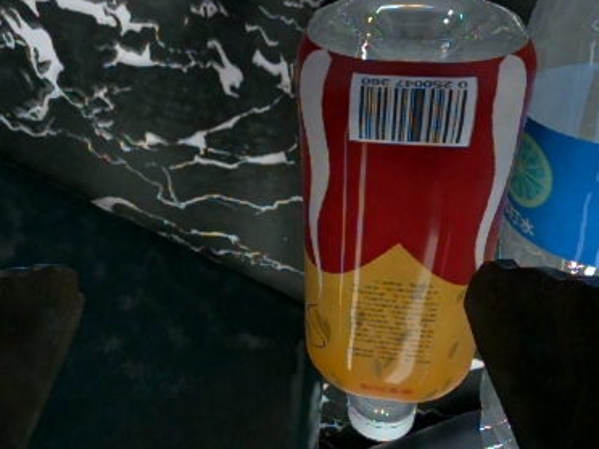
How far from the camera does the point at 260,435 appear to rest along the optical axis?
0.724 feet

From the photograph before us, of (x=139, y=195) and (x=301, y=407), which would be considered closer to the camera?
(x=301, y=407)

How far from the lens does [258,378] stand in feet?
0.784

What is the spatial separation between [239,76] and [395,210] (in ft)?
0.301

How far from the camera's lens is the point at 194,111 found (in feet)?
0.783

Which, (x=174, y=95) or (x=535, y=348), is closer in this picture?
(x=535, y=348)

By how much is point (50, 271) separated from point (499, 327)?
0.086 meters

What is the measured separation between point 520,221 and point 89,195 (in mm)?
189

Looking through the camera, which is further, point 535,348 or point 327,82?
point 327,82

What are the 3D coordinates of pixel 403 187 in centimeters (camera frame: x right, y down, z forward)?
(2.9, -1.1, 16.8)

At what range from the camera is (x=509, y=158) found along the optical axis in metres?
0.167

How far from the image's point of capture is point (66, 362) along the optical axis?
0.205 meters

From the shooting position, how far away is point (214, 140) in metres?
0.245

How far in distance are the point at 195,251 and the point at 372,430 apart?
112 millimetres

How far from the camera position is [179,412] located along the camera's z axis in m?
0.212

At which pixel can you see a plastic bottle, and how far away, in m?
(404, 73), 0.148 m

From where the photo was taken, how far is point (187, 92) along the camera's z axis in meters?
0.234

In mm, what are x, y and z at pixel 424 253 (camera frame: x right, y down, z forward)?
(38, 8, 181)
